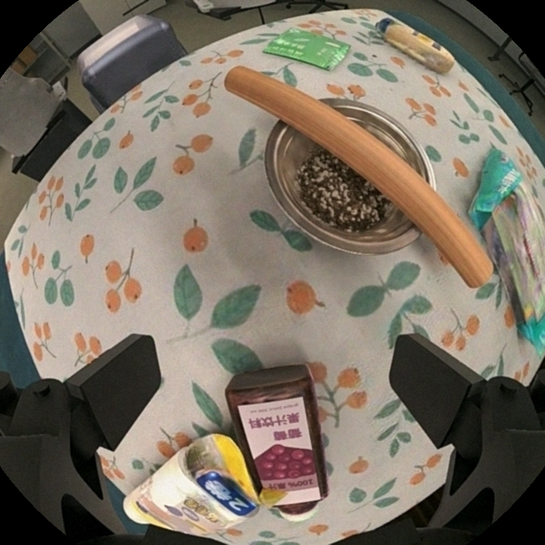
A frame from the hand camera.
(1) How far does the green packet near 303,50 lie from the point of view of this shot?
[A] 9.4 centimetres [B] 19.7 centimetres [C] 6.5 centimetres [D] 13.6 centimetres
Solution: B
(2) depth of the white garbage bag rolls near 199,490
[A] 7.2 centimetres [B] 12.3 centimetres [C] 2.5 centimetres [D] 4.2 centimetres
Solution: B
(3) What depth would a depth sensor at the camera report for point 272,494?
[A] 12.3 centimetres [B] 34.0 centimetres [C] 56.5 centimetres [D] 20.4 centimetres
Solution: A
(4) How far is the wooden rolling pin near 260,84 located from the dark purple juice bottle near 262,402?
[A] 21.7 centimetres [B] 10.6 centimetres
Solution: A
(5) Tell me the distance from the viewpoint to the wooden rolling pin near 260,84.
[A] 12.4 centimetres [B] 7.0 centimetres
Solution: A
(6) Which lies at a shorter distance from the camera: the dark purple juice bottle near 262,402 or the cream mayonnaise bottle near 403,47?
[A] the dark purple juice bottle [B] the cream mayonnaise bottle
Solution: A
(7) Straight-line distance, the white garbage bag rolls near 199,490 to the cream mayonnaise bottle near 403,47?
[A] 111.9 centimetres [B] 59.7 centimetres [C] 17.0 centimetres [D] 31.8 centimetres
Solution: B
